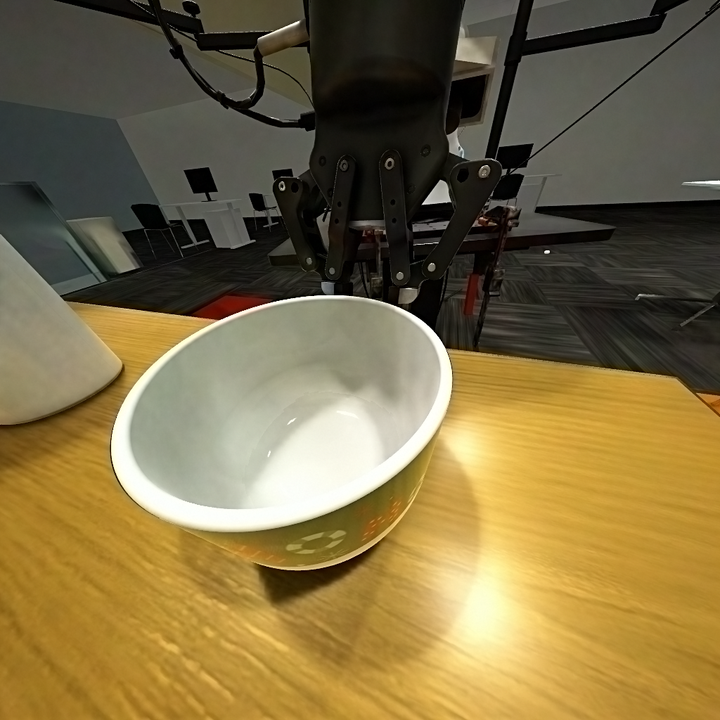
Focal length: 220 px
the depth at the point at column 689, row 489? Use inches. I'd estimate 4.8 inches.
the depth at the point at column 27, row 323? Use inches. I'd estimate 6.5 inches.
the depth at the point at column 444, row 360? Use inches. I'd estimate 3.2 inches.
